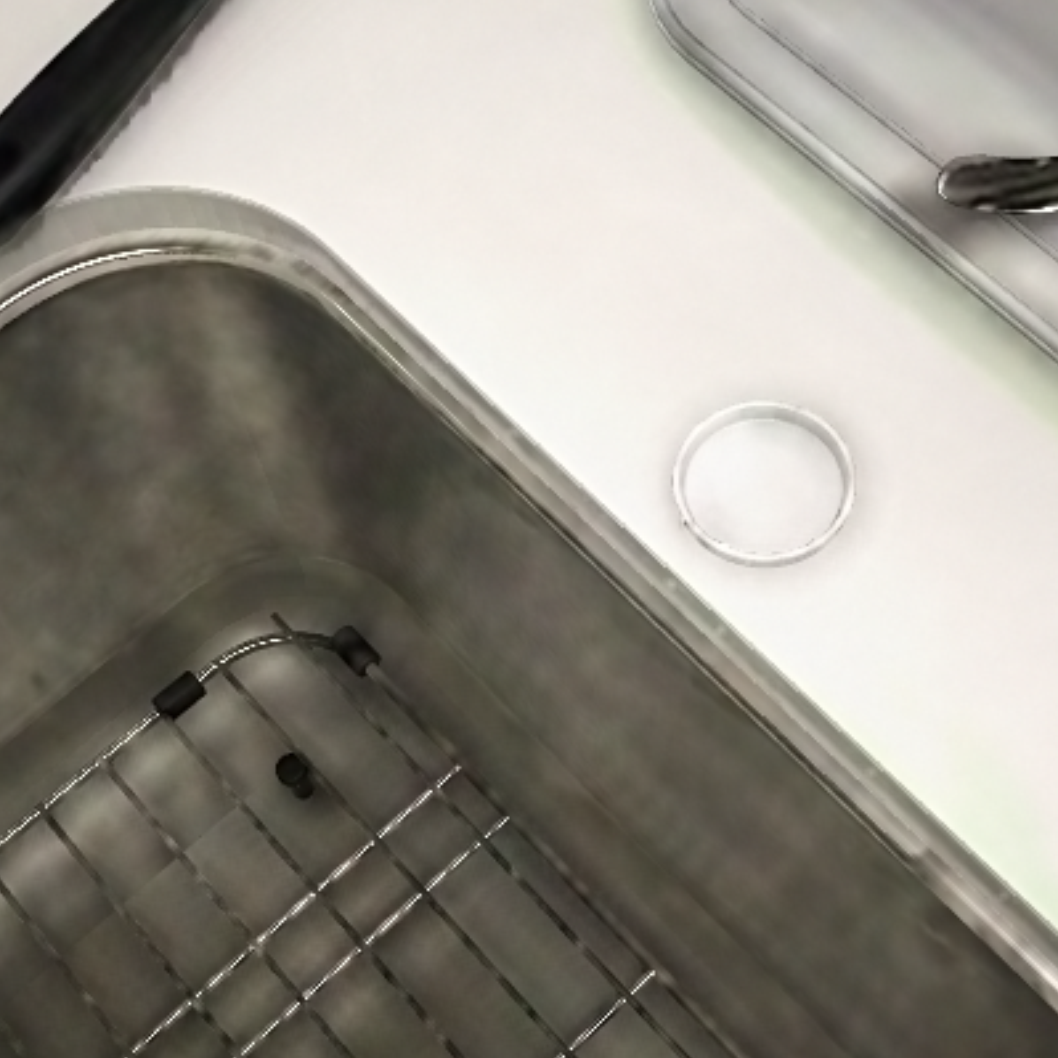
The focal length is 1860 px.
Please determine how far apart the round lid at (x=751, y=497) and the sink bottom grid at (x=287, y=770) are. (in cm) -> ~27.1 cm.
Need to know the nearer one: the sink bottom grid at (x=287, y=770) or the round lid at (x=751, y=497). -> The round lid.
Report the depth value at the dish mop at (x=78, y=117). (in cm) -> ~50.2 cm.
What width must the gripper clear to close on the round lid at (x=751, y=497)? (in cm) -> ~4.4 cm.
